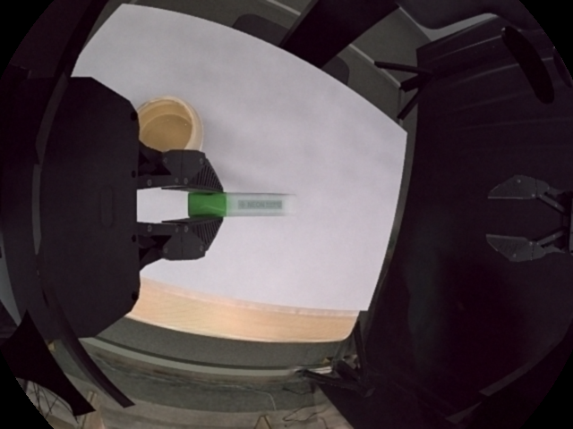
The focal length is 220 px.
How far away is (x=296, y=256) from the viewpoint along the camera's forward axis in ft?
1.314

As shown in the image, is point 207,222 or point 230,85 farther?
point 230,85

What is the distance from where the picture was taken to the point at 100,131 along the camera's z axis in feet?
0.157

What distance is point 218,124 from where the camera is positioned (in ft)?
1.082

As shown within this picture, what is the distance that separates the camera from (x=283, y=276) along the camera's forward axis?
0.392 meters

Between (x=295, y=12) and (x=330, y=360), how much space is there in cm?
241.0

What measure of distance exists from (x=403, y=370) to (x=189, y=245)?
1.521m

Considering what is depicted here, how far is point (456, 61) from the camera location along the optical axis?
0.905 m

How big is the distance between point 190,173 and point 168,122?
0.228m

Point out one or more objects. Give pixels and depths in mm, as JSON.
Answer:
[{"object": "highlighter pen", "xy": [242, 209], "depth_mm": 208}]

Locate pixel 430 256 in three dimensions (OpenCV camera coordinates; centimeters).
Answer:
(90.0, 26.1, 114.7)

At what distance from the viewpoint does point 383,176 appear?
0.485m

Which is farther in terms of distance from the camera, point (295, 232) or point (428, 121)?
point (428, 121)

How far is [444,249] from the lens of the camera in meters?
1.084

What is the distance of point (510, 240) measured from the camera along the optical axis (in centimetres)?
17.2

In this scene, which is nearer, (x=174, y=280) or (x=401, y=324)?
(x=174, y=280)

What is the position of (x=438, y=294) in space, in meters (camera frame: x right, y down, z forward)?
(0.887, 0.468, 1.002)

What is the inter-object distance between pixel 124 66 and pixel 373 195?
0.582m
